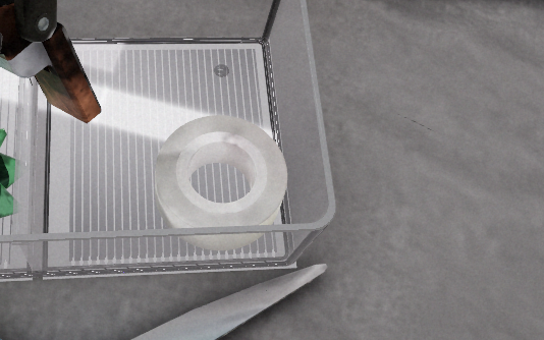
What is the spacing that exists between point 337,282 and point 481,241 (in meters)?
0.07

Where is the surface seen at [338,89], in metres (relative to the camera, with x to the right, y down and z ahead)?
(0.031, -0.038, 0.380)

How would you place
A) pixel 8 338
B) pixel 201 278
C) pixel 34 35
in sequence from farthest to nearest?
pixel 201 278 > pixel 8 338 > pixel 34 35

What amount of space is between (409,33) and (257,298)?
6.27 inches

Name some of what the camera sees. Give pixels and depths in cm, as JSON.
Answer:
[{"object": "white roll", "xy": [266, 165], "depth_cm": 32.8}]

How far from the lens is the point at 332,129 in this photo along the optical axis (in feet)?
1.21

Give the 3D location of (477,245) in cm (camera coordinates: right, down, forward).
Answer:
(8.8, 3.3, 35.2)

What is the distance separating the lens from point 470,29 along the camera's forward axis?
15.68 inches

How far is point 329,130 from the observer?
36.8 centimetres

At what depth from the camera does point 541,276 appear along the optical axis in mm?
348

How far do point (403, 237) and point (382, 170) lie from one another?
3.2 centimetres

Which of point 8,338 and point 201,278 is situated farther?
point 201,278

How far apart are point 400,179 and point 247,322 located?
0.10 metres

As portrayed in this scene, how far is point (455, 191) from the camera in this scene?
361mm

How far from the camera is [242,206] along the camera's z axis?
1.045 feet

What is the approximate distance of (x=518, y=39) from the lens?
0.40 metres

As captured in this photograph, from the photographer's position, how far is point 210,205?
317mm

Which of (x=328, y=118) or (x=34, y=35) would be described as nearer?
(x=34, y=35)
